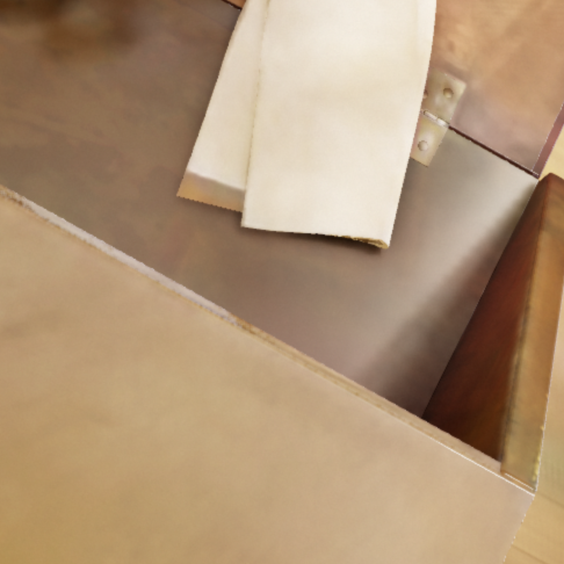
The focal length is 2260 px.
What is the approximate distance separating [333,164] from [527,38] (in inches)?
6.13

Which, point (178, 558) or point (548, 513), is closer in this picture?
point (178, 558)

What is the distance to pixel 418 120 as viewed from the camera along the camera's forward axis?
131.6 centimetres

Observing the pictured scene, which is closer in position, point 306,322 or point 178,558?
point 178,558

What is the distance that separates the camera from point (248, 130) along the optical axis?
4.234 ft

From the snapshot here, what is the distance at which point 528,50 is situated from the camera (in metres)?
1.351

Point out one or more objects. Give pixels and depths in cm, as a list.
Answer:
- beige folded sheet (284, 137): 129.1 cm

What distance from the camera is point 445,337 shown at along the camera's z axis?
50.81 inches

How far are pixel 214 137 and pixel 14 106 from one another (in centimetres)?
11.4

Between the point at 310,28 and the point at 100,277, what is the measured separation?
1.172 feet

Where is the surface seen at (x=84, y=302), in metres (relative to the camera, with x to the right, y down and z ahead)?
(-0.087, 0.009, 0.989)

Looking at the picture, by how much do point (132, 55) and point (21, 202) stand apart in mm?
308

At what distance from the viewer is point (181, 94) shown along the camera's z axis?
1.289 metres

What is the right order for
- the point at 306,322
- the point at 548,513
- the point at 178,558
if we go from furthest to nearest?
the point at 548,513 > the point at 306,322 > the point at 178,558

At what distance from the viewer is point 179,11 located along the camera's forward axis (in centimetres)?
130.0

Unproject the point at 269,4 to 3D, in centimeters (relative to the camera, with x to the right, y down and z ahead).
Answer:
(-0.7, -16.1, 130.7)

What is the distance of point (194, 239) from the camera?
1.272m

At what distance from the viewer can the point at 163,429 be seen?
38.75 inches
